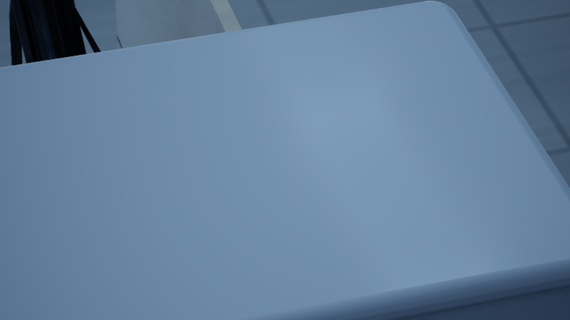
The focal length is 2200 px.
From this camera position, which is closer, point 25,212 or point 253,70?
point 25,212

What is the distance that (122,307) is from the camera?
0.61 m

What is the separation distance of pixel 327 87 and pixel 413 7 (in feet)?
0.18

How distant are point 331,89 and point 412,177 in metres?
0.05

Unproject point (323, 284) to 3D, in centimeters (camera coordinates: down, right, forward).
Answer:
(3.5, 1.1, 61.6)

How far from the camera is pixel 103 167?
2.159 ft

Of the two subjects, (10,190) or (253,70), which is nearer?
(10,190)

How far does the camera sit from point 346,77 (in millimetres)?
697

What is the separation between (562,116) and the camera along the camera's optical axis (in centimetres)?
298.6

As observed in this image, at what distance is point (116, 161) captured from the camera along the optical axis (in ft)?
2.17

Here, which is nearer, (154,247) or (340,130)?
(154,247)

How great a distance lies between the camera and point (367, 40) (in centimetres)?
71.4

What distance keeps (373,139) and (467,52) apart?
0.06m

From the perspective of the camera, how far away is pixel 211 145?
0.67 meters

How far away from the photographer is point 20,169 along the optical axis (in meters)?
0.66

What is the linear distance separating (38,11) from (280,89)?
27.8cm

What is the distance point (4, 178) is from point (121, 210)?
3.9cm

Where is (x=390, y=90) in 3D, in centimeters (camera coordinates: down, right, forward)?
(-2.2, 3.3, 69.1)

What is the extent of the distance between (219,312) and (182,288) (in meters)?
0.01

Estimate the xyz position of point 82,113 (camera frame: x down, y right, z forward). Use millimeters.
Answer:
(-14, -63, 680)

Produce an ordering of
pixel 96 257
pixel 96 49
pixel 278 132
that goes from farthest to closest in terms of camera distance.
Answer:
pixel 96 49 → pixel 278 132 → pixel 96 257

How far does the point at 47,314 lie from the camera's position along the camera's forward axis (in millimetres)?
605

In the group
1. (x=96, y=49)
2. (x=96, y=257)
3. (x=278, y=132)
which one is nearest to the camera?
(x=96, y=257)
